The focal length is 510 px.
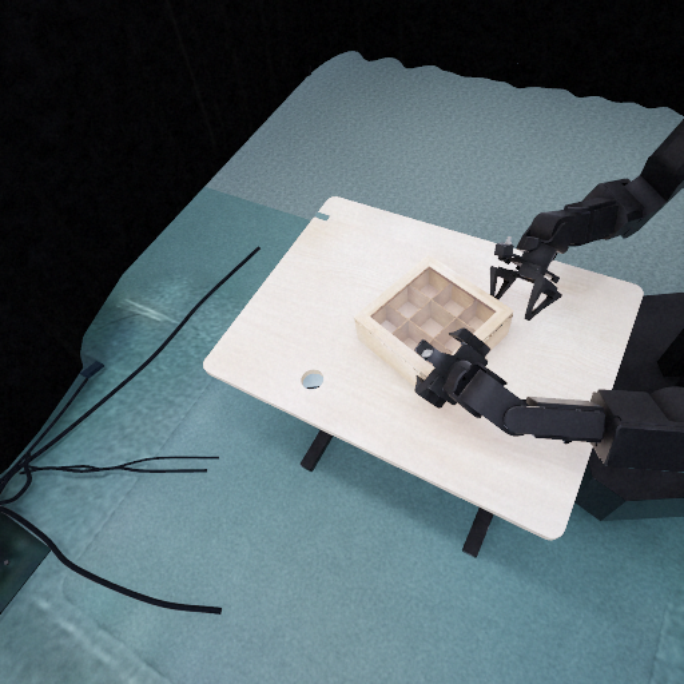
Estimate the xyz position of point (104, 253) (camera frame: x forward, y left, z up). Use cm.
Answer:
(209.6, 98.2, 36.8)

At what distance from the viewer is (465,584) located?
140.9 cm

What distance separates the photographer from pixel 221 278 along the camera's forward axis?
213.5 cm

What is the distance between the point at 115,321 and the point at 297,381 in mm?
1299

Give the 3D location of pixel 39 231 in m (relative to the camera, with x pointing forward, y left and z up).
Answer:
(1.739, 1.039, 0.378)

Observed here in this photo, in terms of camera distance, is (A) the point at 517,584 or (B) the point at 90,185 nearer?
(A) the point at 517,584

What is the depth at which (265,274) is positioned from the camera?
2.116 m

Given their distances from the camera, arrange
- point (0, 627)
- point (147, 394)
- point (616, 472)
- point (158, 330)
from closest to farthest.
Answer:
point (616, 472), point (0, 627), point (147, 394), point (158, 330)

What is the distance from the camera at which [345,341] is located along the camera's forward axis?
3.740ft

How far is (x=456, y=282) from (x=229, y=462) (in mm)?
1018

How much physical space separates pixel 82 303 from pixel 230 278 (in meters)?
0.590

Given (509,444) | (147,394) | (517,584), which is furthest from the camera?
(147,394)

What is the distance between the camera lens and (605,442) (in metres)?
0.773

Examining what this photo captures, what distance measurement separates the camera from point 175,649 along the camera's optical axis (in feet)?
4.631

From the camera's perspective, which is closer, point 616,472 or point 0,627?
point 616,472

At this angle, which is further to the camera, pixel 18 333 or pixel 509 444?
pixel 18 333

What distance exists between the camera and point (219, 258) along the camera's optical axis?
7.214 ft

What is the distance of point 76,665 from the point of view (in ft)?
4.661

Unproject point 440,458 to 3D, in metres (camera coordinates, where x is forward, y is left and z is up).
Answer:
(0.970, -0.188, -0.224)

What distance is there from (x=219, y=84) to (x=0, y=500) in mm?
1894

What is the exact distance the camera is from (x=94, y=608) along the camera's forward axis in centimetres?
149.6

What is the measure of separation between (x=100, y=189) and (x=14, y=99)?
0.435 metres

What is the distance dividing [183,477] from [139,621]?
424 millimetres
